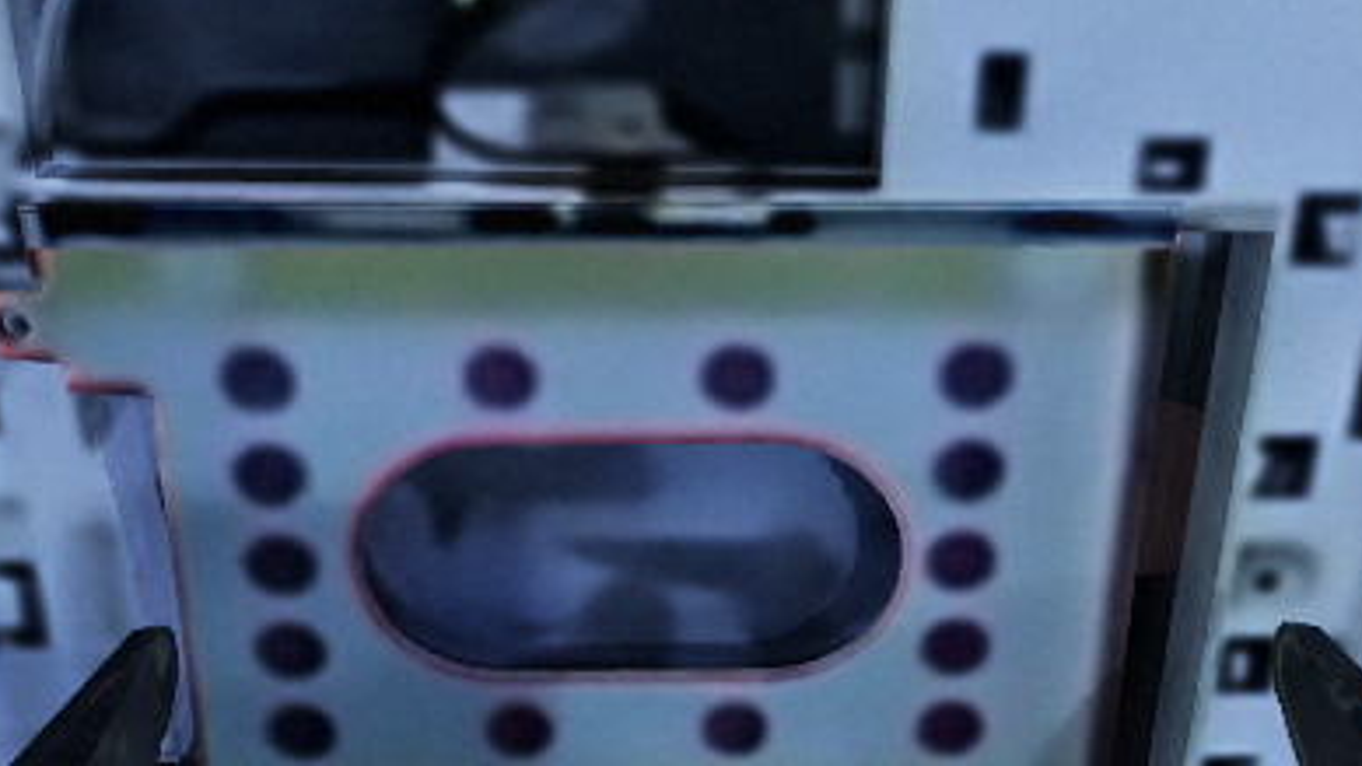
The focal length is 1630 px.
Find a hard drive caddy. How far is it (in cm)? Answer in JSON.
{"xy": [1020, 666], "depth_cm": 16.2}
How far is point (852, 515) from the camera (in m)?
0.167
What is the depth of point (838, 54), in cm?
14.1
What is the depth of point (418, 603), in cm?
17.1
